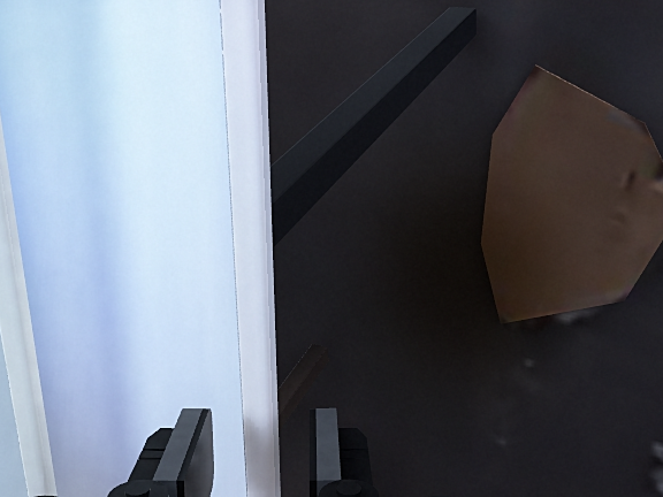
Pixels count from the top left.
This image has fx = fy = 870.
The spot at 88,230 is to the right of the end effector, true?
no

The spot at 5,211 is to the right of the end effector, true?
no

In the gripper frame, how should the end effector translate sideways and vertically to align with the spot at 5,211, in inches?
In the tool frame, pointing the fingers straight at the spot at 5,211 calls for a shift of 2.6 inches to the left and 2.2 inches up.

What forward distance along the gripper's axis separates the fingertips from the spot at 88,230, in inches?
The remaining forward travel before the fingers are even with the spot at 88,230 is 2.0 inches.

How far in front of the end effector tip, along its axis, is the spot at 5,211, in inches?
Projected onto the approach axis, the distance from the fingertips to the spot at 5,211 comes to 1.1 inches.

